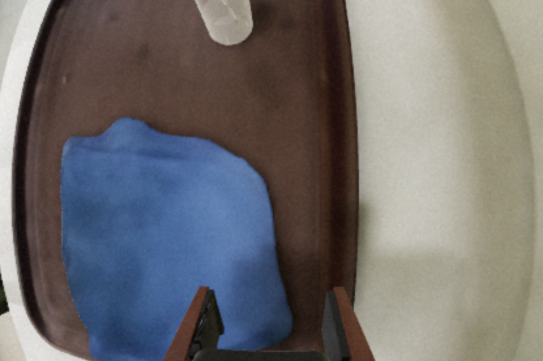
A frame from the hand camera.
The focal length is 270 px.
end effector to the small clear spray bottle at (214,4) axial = 7.6 cm
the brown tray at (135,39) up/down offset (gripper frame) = Up: 15.2 cm
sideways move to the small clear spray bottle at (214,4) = Left: 3.5 cm
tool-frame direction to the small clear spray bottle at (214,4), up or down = Up
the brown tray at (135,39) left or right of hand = Left
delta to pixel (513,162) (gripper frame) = Right: 22.7 cm, up: 5.4 cm and forward: 10.3 cm
